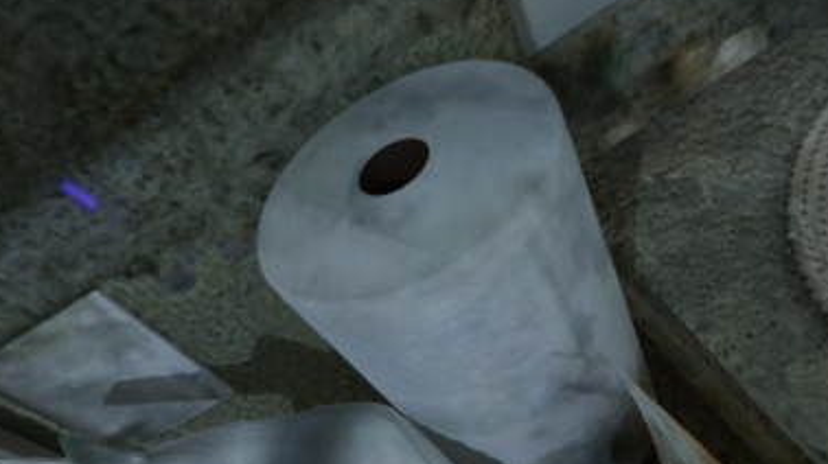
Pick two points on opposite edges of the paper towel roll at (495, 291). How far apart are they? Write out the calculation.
Real span ≈ 14.9 cm
Endpoints: (333, 346), (608, 254)
Apparent span = √((608 - 333)² + (346 - 254)²) = 290 px
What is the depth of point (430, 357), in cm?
26.5
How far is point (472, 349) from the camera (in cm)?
26.3
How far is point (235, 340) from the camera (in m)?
0.453
